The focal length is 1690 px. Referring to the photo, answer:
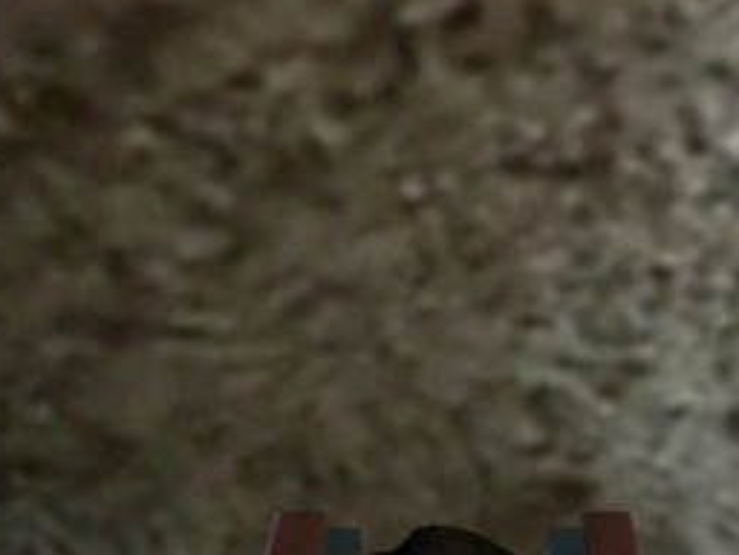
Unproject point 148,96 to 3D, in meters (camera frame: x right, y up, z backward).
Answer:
(-0.027, 0.022, -0.210)

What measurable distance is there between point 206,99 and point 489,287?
0.044 metres

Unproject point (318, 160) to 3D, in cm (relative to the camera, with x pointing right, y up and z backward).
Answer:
(-0.6, 1.5, -21.2)

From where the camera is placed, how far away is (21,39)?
0.212m

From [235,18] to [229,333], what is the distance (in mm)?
42

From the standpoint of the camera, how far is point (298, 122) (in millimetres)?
210

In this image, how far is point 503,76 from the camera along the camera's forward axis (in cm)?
21.0

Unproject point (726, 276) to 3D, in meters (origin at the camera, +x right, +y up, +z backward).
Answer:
(0.046, 0.000, -0.214)

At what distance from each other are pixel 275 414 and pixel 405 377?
0.72 inches

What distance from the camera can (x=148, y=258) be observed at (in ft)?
0.712

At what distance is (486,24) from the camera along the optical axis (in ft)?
0.677

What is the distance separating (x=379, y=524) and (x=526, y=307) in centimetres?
3.7

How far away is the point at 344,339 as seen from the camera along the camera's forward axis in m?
0.223

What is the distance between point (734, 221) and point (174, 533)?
8.7cm

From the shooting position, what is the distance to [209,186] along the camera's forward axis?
212mm

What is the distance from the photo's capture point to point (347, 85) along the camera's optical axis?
8.20 inches

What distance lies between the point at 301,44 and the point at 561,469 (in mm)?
66

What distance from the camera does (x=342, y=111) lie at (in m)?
0.210
